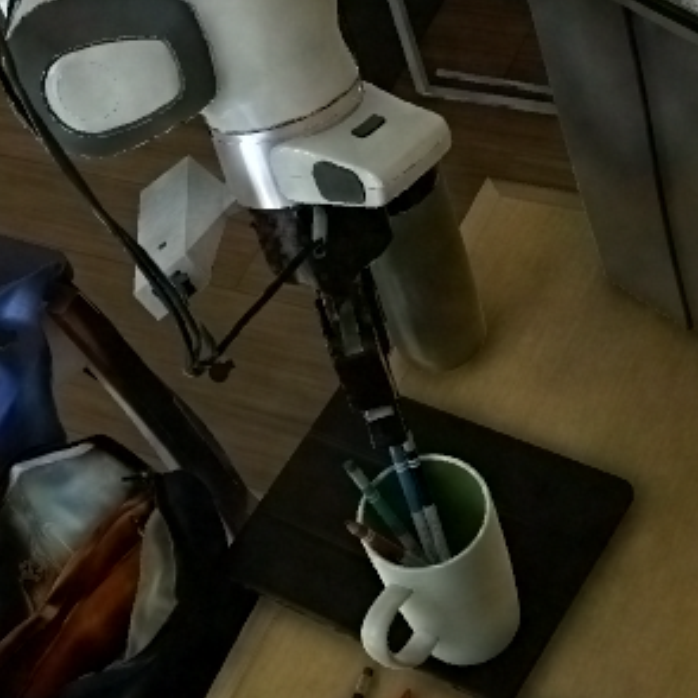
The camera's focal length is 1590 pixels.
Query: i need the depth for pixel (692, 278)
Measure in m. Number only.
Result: 1.15
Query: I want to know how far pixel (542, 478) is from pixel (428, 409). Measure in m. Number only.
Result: 0.11
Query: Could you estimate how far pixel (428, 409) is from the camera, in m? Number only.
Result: 1.23
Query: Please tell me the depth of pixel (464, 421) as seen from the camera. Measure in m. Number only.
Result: 1.21
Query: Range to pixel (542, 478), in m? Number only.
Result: 1.17
